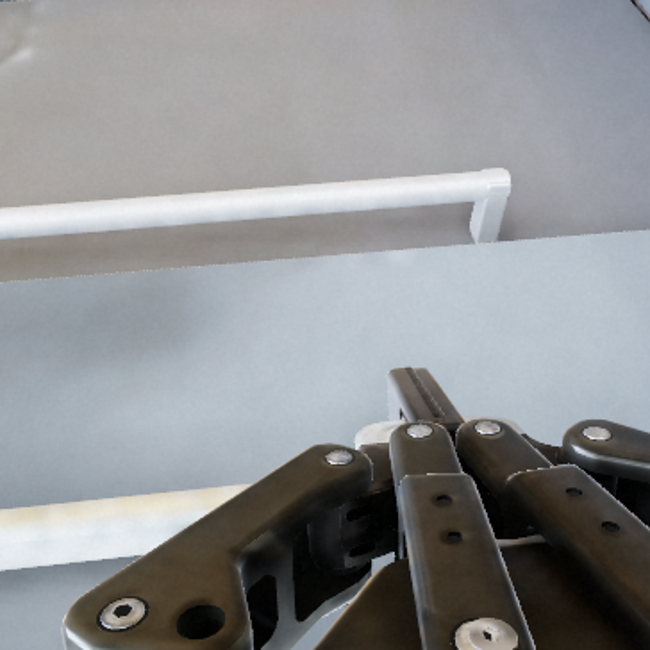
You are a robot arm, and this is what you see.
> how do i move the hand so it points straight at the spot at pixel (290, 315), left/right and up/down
About 2.8 cm to the left and 0.3 cm up.
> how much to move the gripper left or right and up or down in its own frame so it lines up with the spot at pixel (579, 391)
The sideways and vertical offset from the gripper's axis to the spot at pixel (579, 391) is 6.8 cm to the right and 1.6 cm down.
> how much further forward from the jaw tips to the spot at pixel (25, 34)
33.6 cm along the approach axis.
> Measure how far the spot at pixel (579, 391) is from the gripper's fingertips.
Approximately 7.9 cm.
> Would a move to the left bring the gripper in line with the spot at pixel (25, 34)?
Yes.
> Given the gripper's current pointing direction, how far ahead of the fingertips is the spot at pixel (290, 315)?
Still 7.6 cm.
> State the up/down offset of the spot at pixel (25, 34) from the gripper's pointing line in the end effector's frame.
That's 13.0 cm up, gripper frame.
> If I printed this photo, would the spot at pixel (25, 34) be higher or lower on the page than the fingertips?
In the photo, the spot at pixel (25, 34) appears higher than the fingertips.
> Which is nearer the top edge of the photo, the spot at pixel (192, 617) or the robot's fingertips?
The robot's fingertips are closer to the top edge than the spot at pixel (192, 617).
